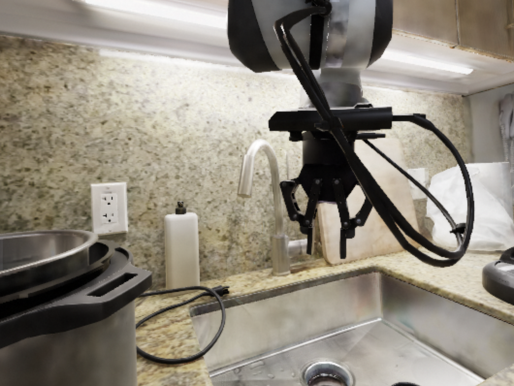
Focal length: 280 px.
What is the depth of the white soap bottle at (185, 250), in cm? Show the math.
Physical span ≈ 7.4 cm
Opposite edges: (165, 251), (198, 250)
Span in the image = √((198 - 165)² + (251 - 250)²) = 33 px
Distance from the camera = focal length × physical span / span in the image = 280 × 7.4 / 33 = 62.8 cm
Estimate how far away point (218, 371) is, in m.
0.594
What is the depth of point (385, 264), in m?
0.791
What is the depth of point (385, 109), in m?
0.287
